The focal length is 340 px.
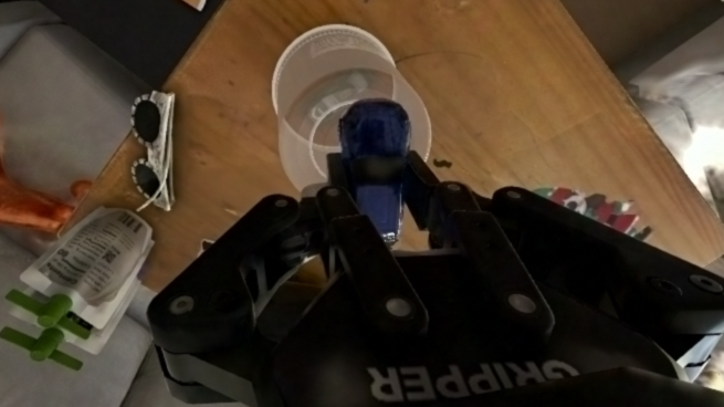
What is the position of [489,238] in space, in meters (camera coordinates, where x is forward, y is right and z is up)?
(0.097, 0.031, -0.008)

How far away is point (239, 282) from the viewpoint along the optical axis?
0.270ft

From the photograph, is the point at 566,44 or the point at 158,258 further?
the point at 158,258

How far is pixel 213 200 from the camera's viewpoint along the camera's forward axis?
1.130ft

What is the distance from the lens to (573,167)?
1.289ft

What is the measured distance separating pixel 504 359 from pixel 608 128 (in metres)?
0.384

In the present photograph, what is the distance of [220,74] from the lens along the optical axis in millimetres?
280

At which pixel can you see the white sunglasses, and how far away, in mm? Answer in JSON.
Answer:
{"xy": [148, 174], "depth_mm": 299}

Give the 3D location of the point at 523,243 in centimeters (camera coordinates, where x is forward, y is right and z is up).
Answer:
(13.8, 5.6, -1.3)

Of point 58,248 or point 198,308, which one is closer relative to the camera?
point 198,308

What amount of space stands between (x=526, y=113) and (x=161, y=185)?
35.4 cm

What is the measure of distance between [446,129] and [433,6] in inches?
4.50

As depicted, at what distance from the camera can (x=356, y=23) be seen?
0.917 ft

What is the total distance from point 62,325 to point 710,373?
1.636m

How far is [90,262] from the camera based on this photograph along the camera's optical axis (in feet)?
0.913

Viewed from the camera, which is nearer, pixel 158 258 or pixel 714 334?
pixel 714 334

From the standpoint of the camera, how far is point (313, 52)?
0.723 ft

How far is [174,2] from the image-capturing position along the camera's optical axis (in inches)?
25.84
